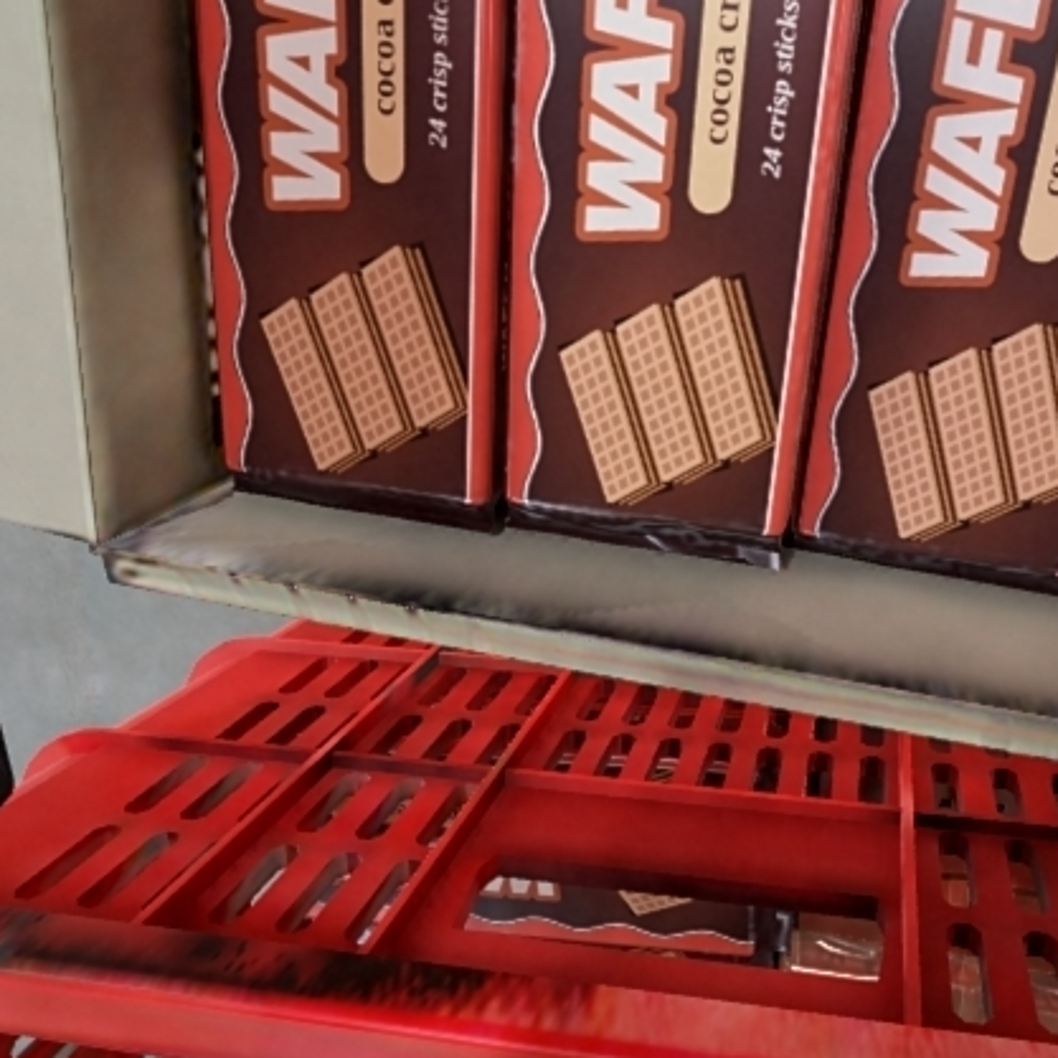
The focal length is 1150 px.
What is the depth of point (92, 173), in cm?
28.2
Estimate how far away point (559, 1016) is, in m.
0.198
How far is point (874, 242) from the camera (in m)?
0.317
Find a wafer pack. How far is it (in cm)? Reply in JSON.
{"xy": [318, 112], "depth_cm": 30.5}
